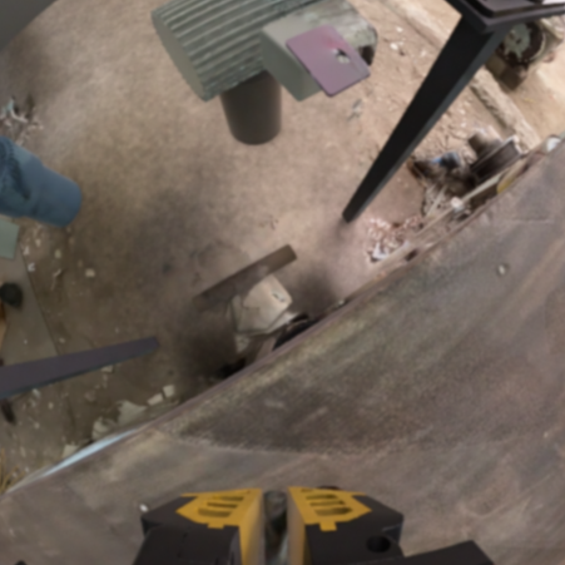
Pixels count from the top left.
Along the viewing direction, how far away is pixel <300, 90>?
51.1 centimetres
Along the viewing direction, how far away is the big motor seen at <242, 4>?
48.6 centimetres
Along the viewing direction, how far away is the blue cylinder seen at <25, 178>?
75.4 centimetres
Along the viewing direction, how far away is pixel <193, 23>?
49.0 centimetres
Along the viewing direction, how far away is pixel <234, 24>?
51.5 centimetres
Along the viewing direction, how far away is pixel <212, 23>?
50.0 centimetres
